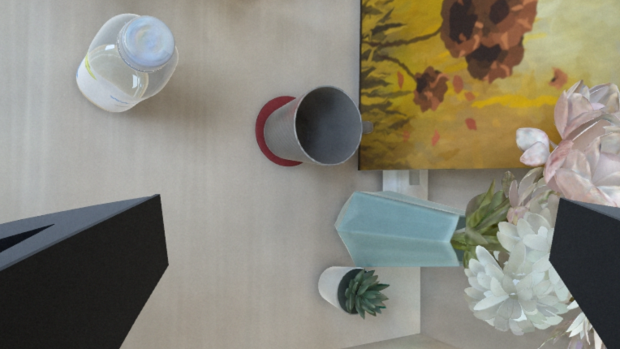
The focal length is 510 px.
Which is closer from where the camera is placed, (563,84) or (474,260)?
(474,260)

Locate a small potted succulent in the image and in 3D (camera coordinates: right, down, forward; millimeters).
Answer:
[346,282], at (44, 131, 622)

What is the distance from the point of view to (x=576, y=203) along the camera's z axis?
0.07m

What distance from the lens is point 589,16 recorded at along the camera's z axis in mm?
475

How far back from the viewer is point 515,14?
0.53m

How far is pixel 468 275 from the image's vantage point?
400mm

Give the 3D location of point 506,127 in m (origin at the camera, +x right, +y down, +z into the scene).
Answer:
(0.208, -0.050, 0.535)

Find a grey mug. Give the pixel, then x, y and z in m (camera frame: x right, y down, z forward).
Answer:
(307, 127), at (-0.003, -0.059, 0.655)

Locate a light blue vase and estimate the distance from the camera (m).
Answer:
[410,231], 0.550 m

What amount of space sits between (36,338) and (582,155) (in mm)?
356

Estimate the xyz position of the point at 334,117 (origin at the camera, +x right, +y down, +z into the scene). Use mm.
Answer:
(30, -68, 608)

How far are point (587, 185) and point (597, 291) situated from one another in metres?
0.30

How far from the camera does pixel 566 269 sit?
70 millimetres

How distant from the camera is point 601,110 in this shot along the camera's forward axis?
14.43 inches

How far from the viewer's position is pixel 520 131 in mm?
385

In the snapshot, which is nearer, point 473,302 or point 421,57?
point 473,302

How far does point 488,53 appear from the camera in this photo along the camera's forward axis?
55.4 cm

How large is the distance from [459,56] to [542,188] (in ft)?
0.69

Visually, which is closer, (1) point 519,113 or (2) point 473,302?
(2) point 473,302

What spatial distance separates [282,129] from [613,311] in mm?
512
